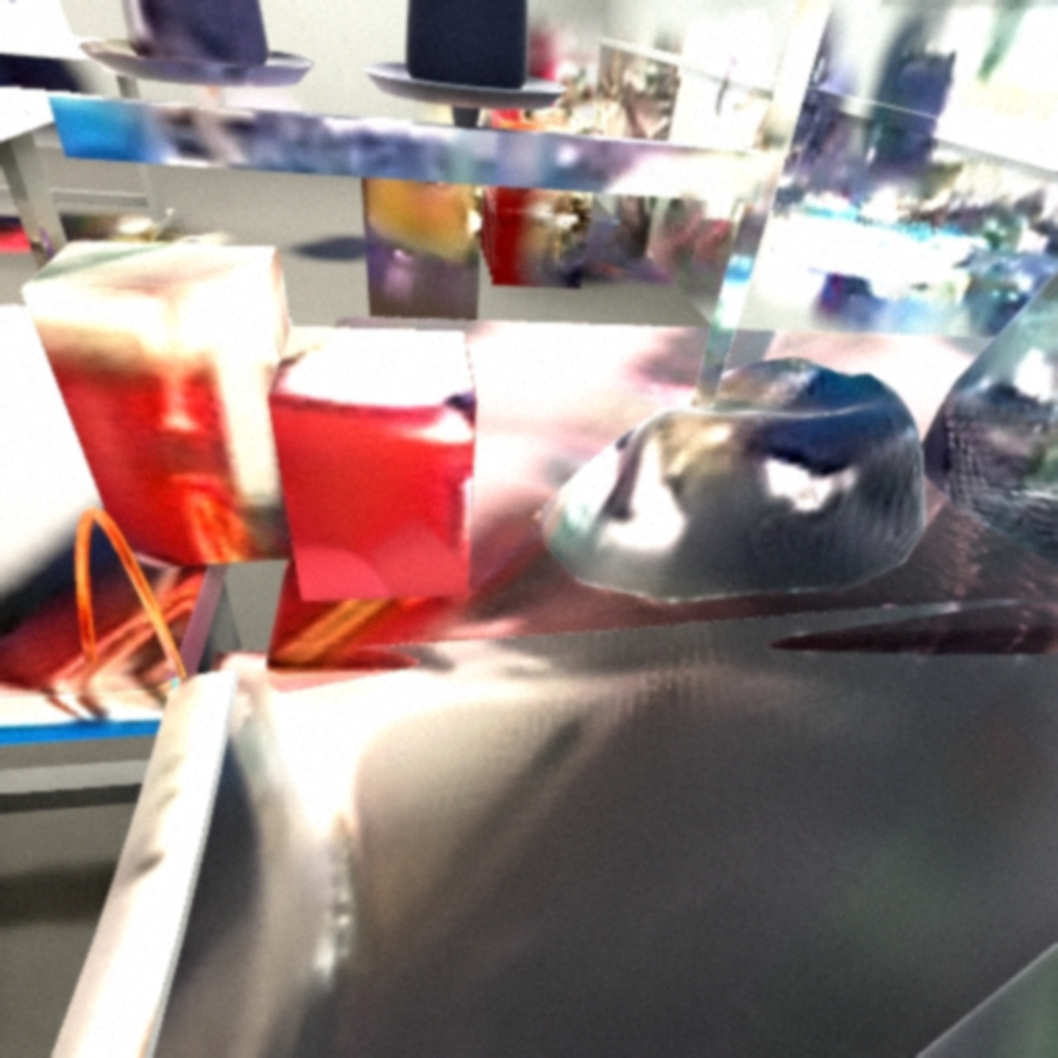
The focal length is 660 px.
4 cm wide hole, the red carton near <364, 519> pass or not
(yes/no)
No.
What's the overall length of the red carton near <364, 519>? Roughly is fine.
16 cm.
Could you estimate how far the red carton near <364, 519> is from the camera? Roughly is fine.
37 cm.
Next, the distance between the red carton near <364, 519> and the red box near <143, 381>. Roughly is fine.
13 cm.
